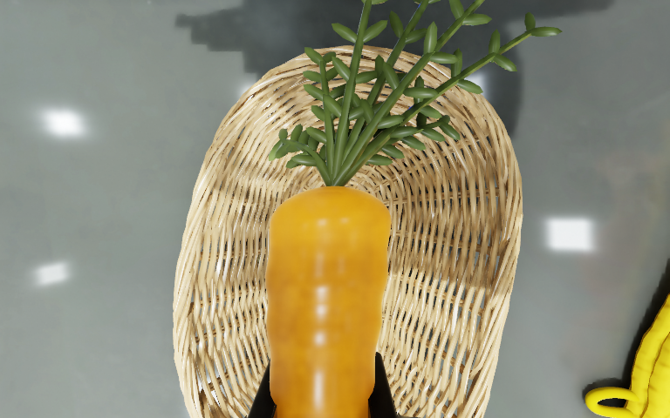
How far does the camera sit from the orange carrot near [342, 304]? A rough figure will do.
3 inches
depth of pixel [536, 217]
A rough figure will do.
8 inches
Checking: how far is the wicker basket near [481, 386] from my camera right now? A rough figure will do.
6 inches
How far off is the wicker basket near [481, 386] from the orange carrot near [342, 304]? A rough figure will do.
4 inches
Give the depth of pixel [517, 319] relative to the camera. A rough figure will do.
8 inches
Compute the depth of pixel [575, 138] in camera coordinates. A rough figure will do.
8 inches
whats closer to the camera pixel [490, 265] or pixel [21, 35]
Pixel [490, 265]
